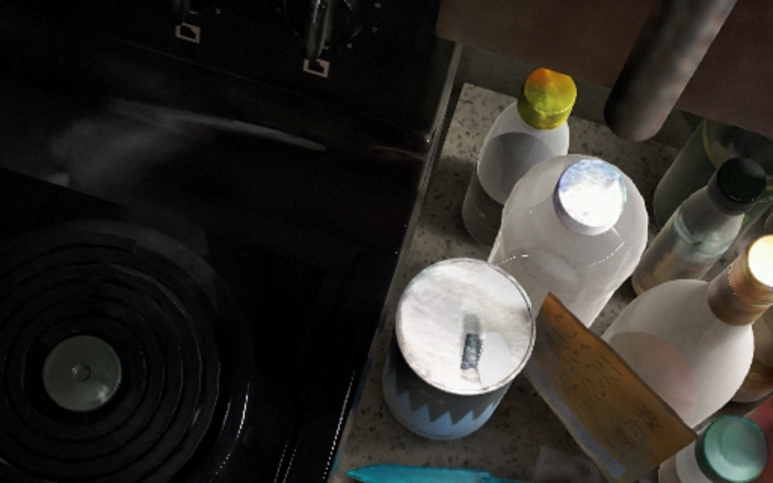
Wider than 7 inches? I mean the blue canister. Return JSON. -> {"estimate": false}
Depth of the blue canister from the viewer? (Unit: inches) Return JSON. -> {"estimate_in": 29.6}
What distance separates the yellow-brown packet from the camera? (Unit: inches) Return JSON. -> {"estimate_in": 30.8}
